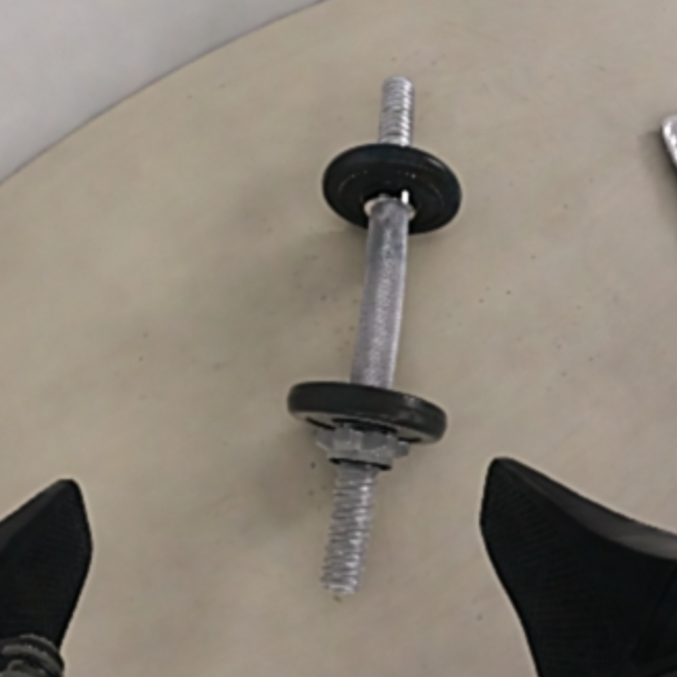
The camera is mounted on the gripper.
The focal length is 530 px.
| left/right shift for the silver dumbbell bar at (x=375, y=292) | right 2.4 in |
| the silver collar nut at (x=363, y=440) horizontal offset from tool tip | right 1.9 in |
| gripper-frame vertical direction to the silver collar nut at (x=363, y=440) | down |
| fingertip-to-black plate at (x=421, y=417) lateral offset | right 2.9 in |
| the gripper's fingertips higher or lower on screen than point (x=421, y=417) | lower |
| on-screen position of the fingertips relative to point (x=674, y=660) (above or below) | above |
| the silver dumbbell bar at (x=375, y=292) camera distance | 11.9 in |
